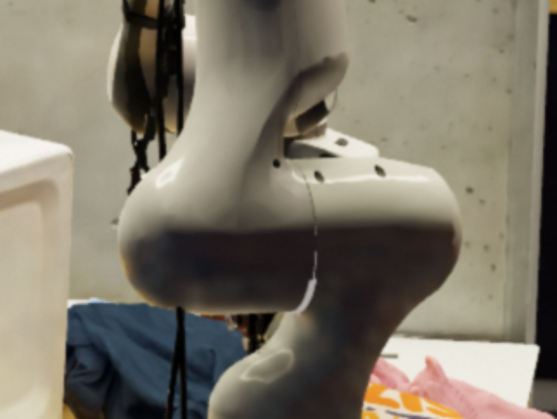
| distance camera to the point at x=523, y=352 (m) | 5.01 |
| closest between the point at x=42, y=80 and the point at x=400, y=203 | point at x=400, y=203 |
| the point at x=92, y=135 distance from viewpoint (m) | 5.04 |
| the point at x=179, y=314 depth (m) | 3.68 |
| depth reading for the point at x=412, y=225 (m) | 3.70 |
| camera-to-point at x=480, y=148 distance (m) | 5.02 |
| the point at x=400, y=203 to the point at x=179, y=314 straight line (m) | 0.18 |
